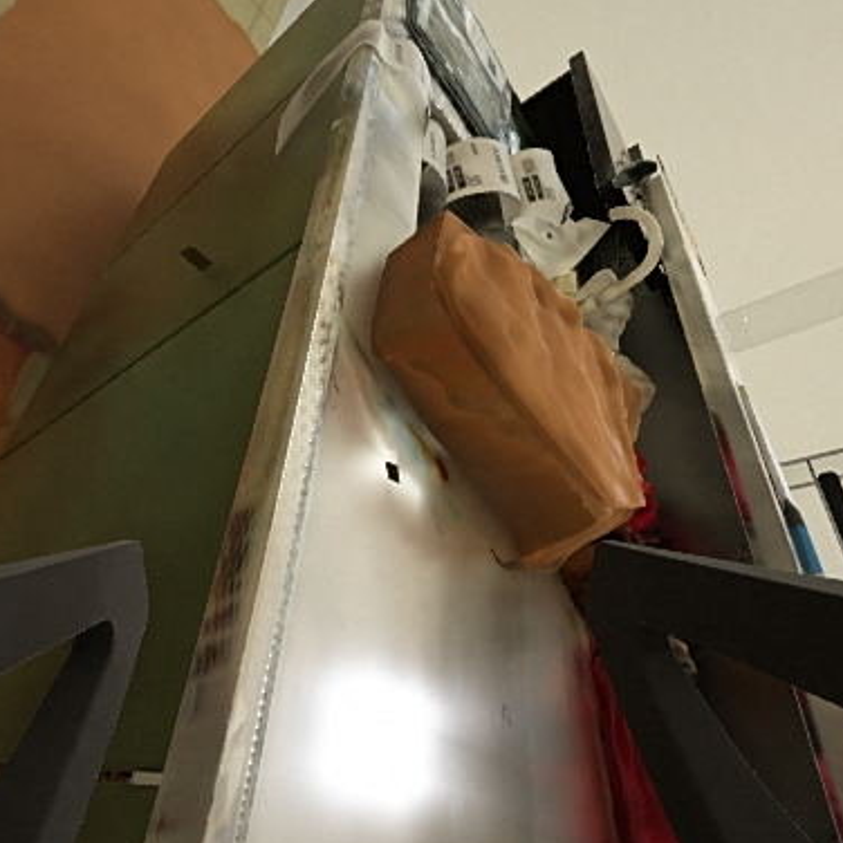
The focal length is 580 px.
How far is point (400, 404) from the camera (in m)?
0.539
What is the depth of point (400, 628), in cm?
43.7
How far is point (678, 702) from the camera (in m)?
0.078
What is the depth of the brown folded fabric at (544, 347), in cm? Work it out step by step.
Physical span ≈ 30.1 cm
Endpoints: (459, 233), (636, 469)
Apparent span = √((636 − 459)² + (469 − 233)²) = 295 px
Distance = focal length × physical span / apparent span = 580 × 30.1 / 295 = 59.2 cm
